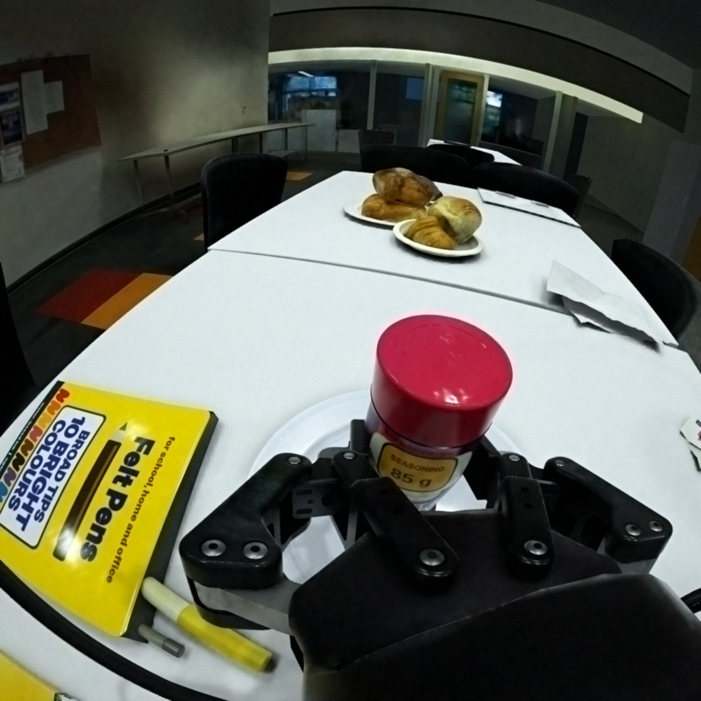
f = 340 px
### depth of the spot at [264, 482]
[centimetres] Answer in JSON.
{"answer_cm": 9.4}

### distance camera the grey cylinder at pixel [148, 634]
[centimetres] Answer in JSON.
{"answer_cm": 11.0}

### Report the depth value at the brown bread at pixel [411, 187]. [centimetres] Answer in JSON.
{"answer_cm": 57.2}

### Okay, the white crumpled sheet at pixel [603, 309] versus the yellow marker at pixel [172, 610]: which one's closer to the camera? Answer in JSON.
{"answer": "yellow marker"}

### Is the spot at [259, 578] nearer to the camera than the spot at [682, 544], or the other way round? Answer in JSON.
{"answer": "spot at [259, 578]"}

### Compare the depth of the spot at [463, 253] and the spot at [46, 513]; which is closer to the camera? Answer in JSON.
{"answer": "spot at [46, 513]"}

